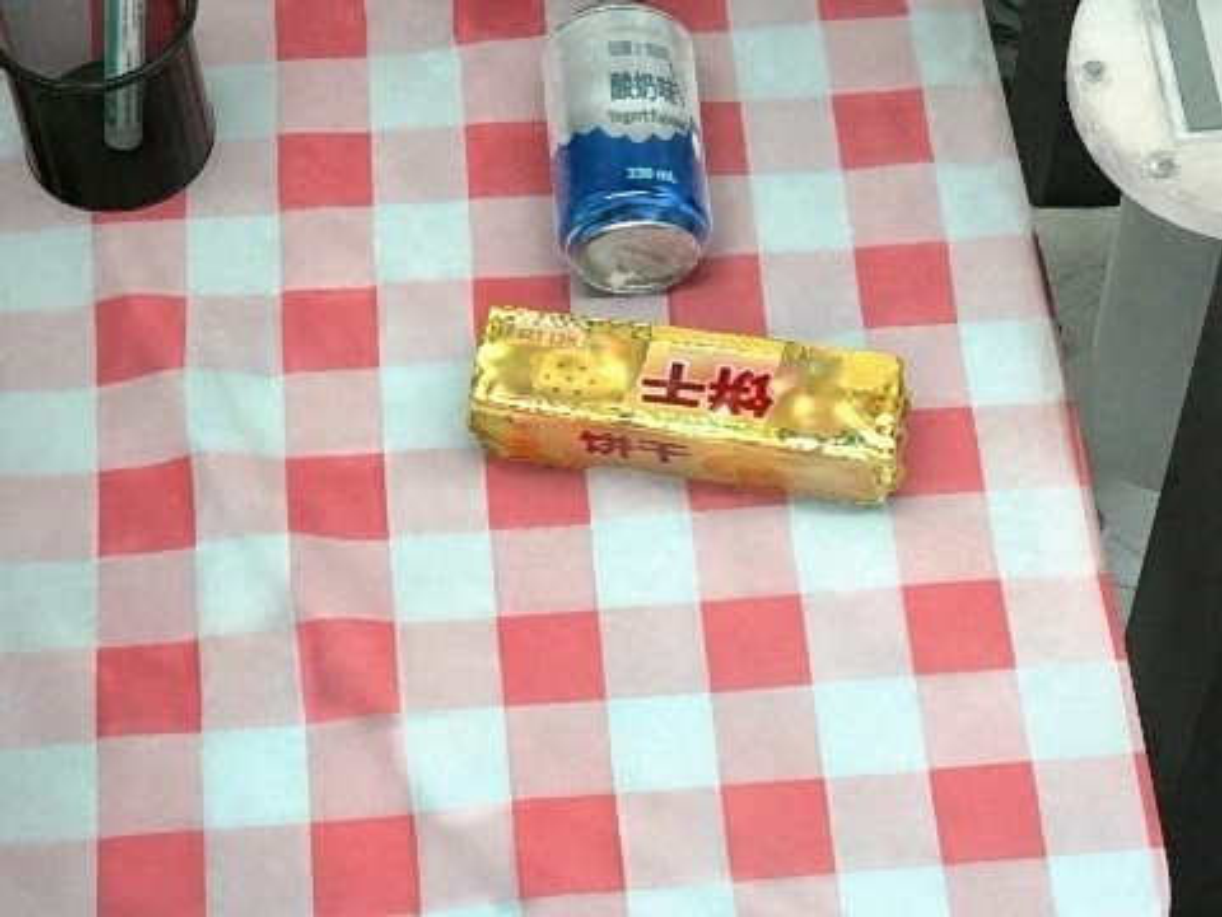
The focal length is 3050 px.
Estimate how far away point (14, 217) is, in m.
1.31
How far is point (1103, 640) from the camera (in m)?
1.22
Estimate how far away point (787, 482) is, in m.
1.24
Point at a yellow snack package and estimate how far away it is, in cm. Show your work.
Position in the image: (589, 406)
Edge pixels: (471, 377), (906, 432)
Span in the image = √((906 - 471)² + (432 - 377)²) = 438 px
Physical span ≈ 17.6 cm
Depth = focal length × physical span / span in the image = 3050 × 17.6 / 438 = 122.6 cm
